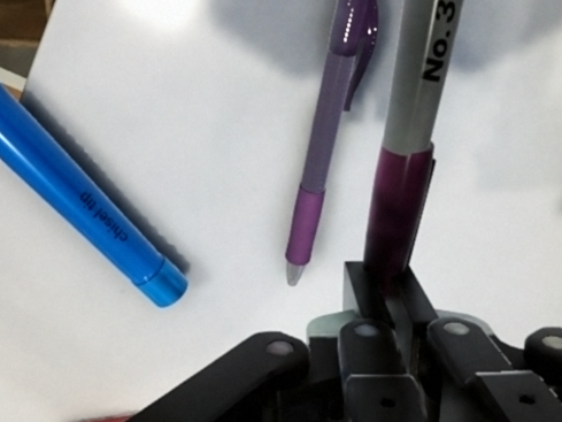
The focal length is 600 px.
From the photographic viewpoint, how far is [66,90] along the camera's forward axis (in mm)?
223

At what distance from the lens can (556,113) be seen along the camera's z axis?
242 millimetres

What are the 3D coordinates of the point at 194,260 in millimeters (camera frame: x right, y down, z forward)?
(-39, 22, 272)

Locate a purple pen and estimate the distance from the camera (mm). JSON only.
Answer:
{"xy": [355, 20], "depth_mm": 205}

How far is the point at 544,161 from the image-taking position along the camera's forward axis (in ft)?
0.84

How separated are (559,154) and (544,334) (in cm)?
15.5

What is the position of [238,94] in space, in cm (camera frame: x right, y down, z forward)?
(-1.6, -4.4, 22.9)

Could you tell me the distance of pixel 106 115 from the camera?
0.754ft

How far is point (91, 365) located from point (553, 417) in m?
0.26

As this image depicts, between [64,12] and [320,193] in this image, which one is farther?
[320,193]

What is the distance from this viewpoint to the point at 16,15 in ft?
1.44

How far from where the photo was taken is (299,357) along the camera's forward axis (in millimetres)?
114

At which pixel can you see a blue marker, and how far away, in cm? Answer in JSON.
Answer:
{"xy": [108, 233], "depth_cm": 23.8}

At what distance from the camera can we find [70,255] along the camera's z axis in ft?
0.87

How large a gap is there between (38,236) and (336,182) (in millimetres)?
129

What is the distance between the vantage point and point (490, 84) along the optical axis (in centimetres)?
23.3

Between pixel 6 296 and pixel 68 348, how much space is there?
4.2cm
